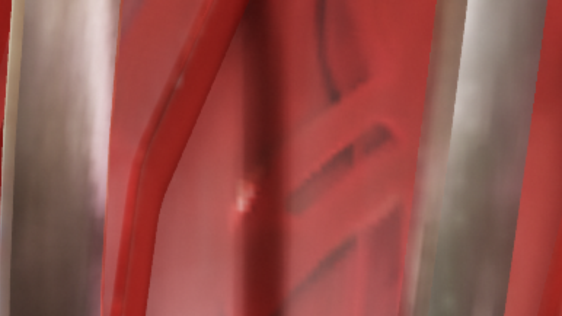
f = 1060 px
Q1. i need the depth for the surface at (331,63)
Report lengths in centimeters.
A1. 22.3cm

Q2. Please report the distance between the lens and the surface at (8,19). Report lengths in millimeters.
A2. 172mm

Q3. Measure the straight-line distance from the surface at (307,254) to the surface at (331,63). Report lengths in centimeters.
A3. 4.1cm

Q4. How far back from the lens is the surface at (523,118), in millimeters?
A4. 96mm

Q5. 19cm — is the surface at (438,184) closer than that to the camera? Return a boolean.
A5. true

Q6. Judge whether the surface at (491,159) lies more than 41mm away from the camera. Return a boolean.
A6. true

